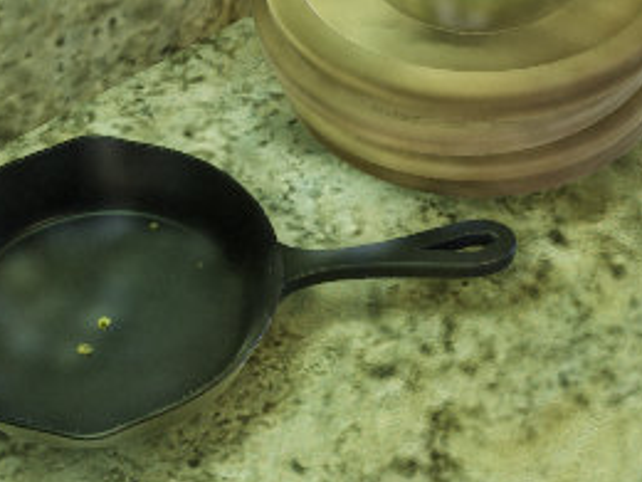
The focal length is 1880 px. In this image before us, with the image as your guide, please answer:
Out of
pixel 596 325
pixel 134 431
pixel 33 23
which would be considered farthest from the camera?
pixel 33 23

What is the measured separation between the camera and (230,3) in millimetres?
918

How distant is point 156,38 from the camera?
899 millimetres

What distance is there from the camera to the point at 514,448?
0.75 meters

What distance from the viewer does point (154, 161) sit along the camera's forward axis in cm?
82.7

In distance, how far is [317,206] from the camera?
2.767 ft

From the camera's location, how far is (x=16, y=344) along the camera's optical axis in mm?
790

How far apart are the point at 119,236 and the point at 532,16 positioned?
20.5 centimetres

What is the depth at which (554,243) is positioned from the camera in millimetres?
823

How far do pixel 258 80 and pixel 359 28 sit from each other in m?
0.10

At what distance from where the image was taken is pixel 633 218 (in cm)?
83.1

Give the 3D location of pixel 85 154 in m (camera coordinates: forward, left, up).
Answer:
(0.832, 0.105, 0.038)

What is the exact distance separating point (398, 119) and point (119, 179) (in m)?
0.13

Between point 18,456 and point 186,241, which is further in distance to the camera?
point 186,241

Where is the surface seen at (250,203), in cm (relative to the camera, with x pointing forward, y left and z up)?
(80.1, 3.0, 1.6)

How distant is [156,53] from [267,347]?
18.7 centimetres

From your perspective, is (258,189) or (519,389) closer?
(519,389)

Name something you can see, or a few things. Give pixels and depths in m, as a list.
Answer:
- wooden plate [475, 169]: 0.811 m
- small black frying pan [146, 278]: 0.812 m
